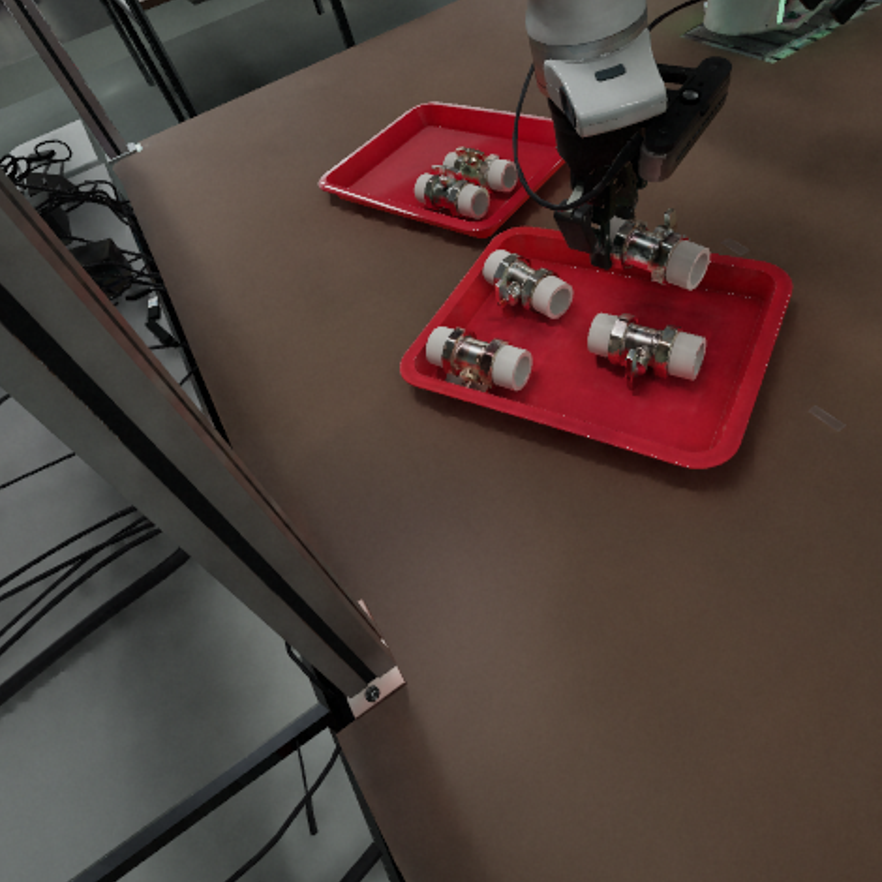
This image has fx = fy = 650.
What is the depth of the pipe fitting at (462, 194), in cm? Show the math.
True size ≈ 10.4 cm
Endpoints: (418, 180), (489, 203)
Size in the image = √((489 - 418)² + (203 - 180)²) = 75 px
Depth = focal length × true size / size in the image = 650 × 10.4 / 75 = 90.1 cm
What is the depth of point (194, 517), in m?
0.31
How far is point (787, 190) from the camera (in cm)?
78.1
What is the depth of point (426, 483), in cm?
59.8
